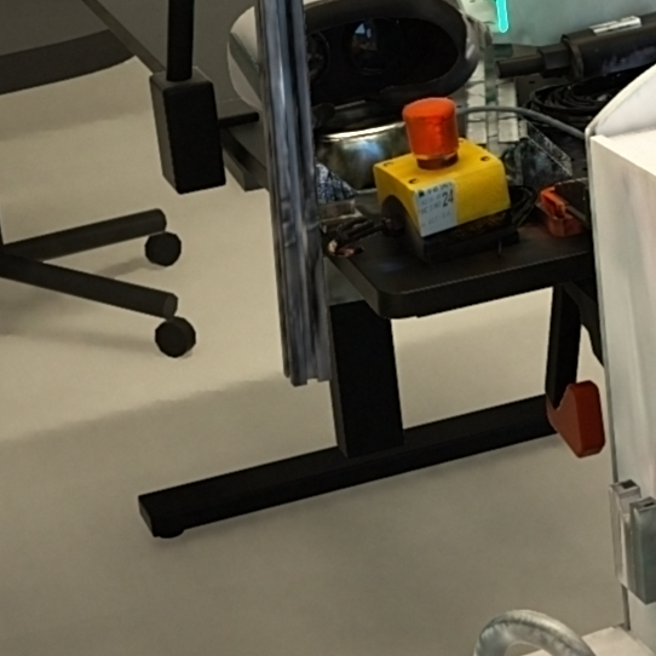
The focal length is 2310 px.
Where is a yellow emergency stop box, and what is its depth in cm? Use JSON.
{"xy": [470, 184], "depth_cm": 163.9}
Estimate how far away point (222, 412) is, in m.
3.104
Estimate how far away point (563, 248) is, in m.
1.647
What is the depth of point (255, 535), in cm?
277.0
